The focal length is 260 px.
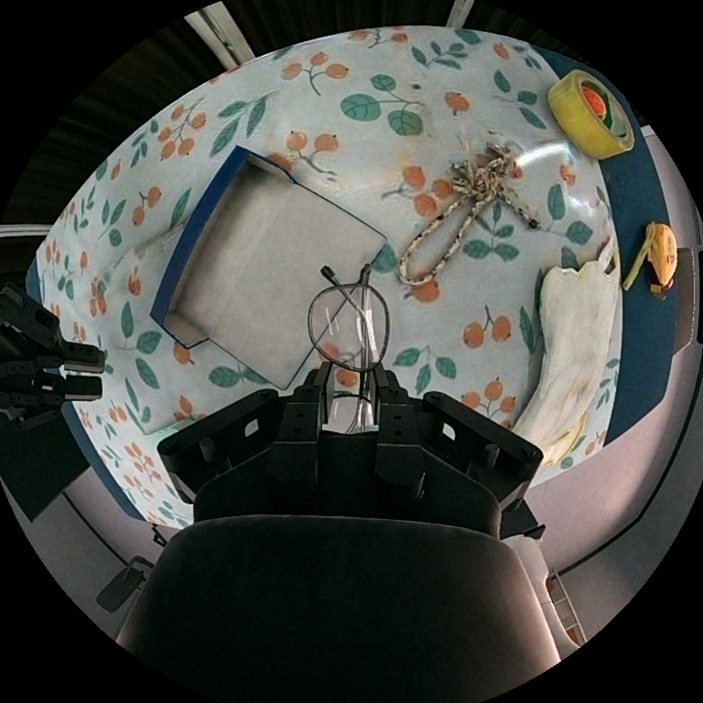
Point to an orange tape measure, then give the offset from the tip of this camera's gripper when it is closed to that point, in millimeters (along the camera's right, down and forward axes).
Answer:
(628,283), offset (313, -95, 10)

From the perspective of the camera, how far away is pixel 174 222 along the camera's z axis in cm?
18.6

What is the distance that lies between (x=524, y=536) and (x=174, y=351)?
57.7 cm

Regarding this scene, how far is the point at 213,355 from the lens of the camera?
0.730 ft

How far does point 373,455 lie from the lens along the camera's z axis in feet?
0.24

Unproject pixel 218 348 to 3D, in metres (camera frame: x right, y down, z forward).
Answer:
(-0.125, -0.003, 0.220)

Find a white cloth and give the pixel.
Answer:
[582,299]

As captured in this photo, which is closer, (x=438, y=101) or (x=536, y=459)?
(x=536, y=459)

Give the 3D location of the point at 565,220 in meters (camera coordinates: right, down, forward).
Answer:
(0.209, -0.128, 0.167)

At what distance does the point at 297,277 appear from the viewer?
19.7cm

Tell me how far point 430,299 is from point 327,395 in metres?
0.12

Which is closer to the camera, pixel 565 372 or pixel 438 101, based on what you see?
pixel 438 101

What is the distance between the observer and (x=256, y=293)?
0.662 feet

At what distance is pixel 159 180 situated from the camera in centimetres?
17.2

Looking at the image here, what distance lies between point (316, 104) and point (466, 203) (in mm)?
160

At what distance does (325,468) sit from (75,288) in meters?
0.43

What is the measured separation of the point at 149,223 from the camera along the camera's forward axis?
0.610ft

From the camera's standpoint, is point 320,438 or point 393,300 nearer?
point 320,438

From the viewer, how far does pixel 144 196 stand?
0.18 m

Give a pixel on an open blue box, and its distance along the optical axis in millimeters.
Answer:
[266, 252], 192 millimeters
